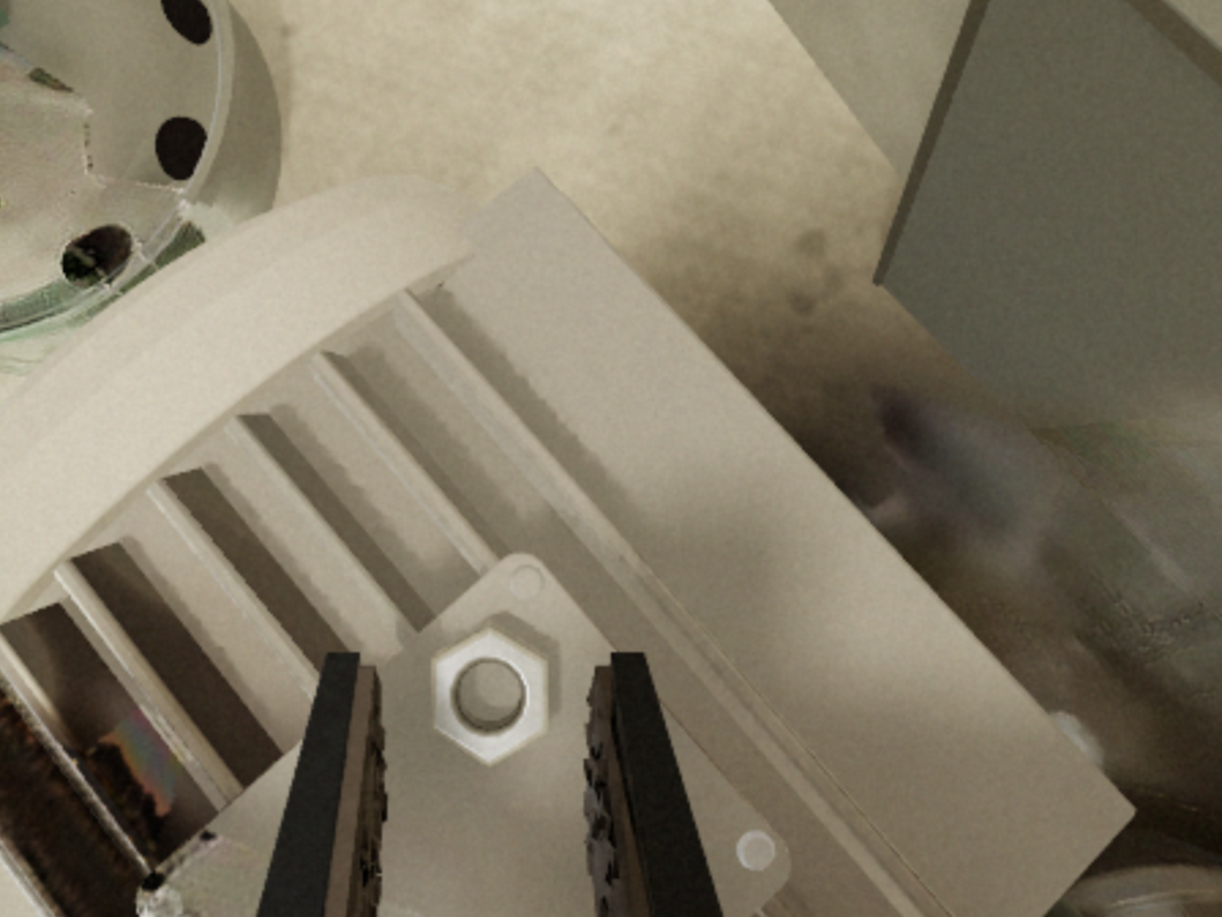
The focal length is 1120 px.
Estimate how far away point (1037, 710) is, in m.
0.19
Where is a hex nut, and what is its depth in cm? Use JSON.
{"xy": [525, 667], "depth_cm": 15.0}
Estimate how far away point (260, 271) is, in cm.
19.2
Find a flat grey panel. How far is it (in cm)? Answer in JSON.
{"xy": [1059, 200], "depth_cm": 95.4}
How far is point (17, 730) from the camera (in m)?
0.19
